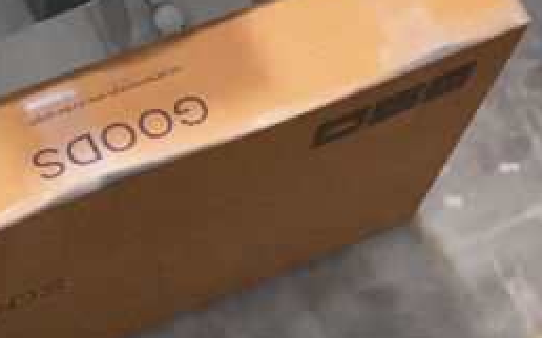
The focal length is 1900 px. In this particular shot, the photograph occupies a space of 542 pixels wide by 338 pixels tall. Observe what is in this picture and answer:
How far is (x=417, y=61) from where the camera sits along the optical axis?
98.91 inches

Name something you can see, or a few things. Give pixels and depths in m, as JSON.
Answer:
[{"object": "orange cardboard box", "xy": [175, 219], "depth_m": 2.620}]

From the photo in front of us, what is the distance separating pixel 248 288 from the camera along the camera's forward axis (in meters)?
3.145

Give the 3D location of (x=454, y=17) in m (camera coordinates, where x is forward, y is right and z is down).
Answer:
(2.554, 0.248, -0.204)

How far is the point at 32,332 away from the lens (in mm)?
2797

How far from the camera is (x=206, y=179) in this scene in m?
2.524

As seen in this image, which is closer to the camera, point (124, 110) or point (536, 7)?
point (124, 110)

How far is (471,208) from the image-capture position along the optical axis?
10.732 ft

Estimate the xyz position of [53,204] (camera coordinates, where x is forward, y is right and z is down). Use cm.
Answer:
(234.8, -26.8, 4.4)

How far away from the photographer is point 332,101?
97.24 inches

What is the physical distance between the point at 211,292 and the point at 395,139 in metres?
0.472

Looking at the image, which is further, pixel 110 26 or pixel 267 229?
pixel 267 229

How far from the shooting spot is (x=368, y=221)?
10.211 feet

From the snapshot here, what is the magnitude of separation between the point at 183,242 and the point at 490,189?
0.755 meters

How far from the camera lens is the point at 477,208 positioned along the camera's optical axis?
3273 millimetres

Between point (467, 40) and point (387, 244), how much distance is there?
74.5cm

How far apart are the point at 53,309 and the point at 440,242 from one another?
2.562ft
